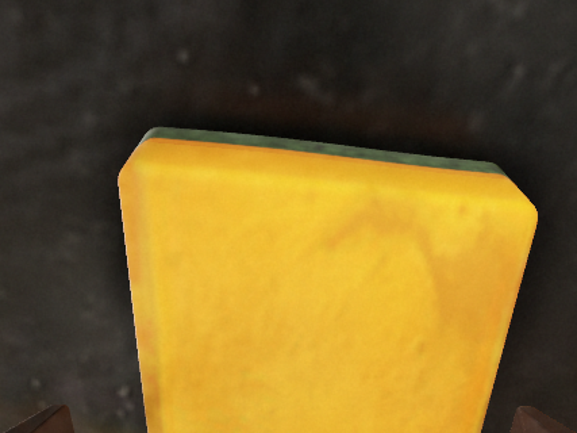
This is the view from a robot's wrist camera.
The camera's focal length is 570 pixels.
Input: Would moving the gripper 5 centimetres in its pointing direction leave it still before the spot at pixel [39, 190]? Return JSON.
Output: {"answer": false}
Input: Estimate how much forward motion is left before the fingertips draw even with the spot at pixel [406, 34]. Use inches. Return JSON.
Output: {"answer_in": 0.8}
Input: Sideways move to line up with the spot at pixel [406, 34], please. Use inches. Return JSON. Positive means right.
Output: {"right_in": 0.8}
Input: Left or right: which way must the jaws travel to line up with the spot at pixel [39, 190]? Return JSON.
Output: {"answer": "left"}
